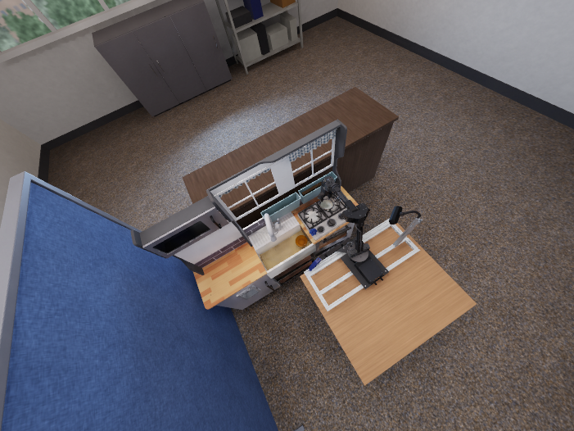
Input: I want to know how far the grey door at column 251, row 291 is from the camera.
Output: 4.6 feet.
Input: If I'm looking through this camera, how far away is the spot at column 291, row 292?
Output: 5.4 feet.
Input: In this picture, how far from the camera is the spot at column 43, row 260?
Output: 1.8 feet.
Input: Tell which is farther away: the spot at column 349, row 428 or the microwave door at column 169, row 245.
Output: The spot at column 349, row 428.
